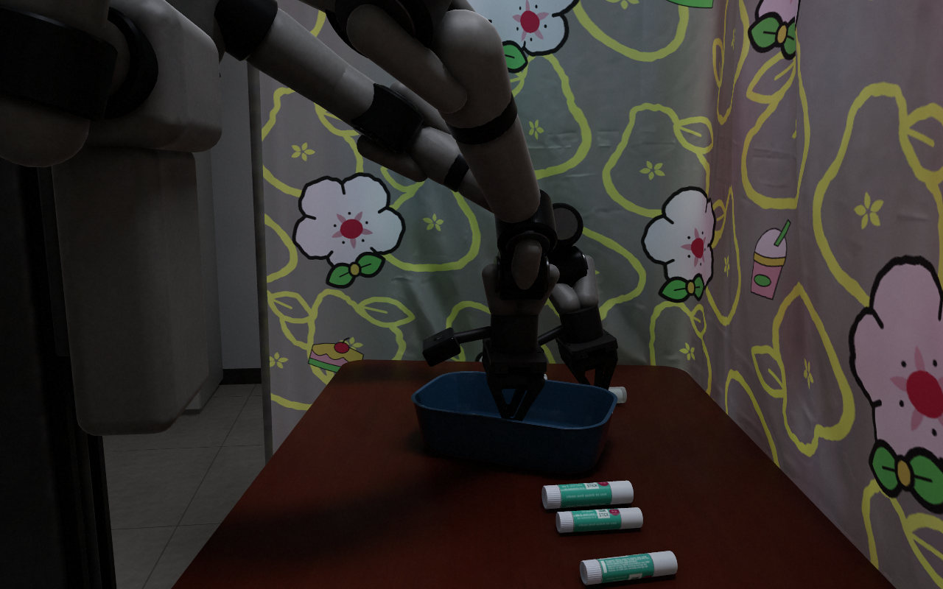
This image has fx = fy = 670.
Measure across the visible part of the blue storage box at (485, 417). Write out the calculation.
Actual span ~ 22.6 cm
Edges: (415, 409), (607, 433)
Span in the image = sqrt((607 - 415)**2 + (433 - 409)**2) = 193 px
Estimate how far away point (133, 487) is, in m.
2.291
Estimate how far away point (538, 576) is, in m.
0.570
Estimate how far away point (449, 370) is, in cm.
115.1
